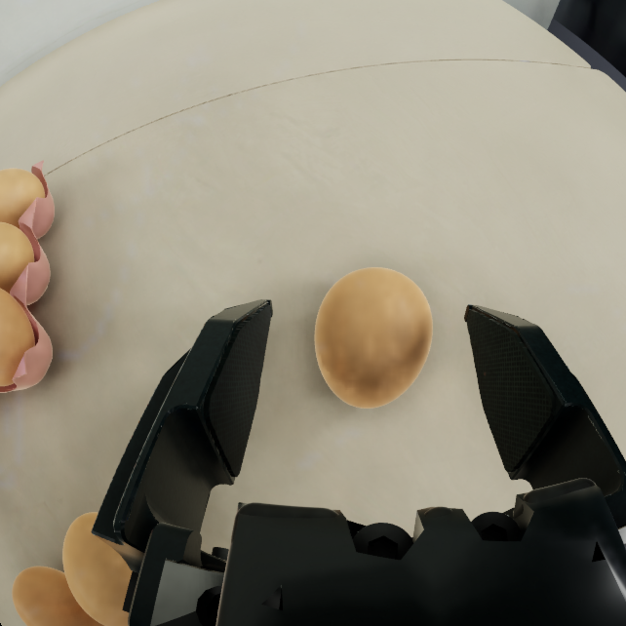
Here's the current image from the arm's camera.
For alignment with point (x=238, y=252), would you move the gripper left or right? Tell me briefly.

I'm going with left.

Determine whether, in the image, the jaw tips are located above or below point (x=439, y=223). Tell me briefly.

In the image, the jaw tips are below point (x=439, y=223).

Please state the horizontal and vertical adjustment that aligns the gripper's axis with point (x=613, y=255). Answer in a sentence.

The gripper should go 16.2 cm to the right and 1.2 cm down.

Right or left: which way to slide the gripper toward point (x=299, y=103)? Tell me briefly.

Confirmed: left.

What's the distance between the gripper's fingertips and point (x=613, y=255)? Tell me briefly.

17.7 cm away.

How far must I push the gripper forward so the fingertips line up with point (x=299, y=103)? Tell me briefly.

That'd be 15.7 cm.

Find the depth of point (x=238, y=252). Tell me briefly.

Roughly 15.9 cm.

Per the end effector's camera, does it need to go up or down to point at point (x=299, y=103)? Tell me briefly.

The gripper should go up.

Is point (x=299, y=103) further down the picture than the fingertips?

No.

